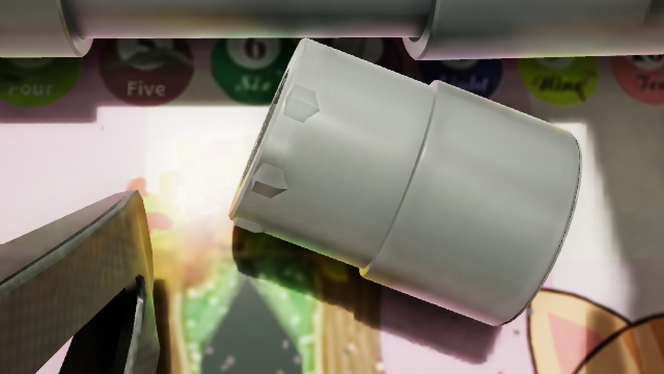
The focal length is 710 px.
<question>Measured side to side, is the gray coupling larger than 54 mm? Yes or no?</question>
<answer>No.</answer>
<question>longest dimension the gray coupling</question>
<answer>44 mm.</answer>
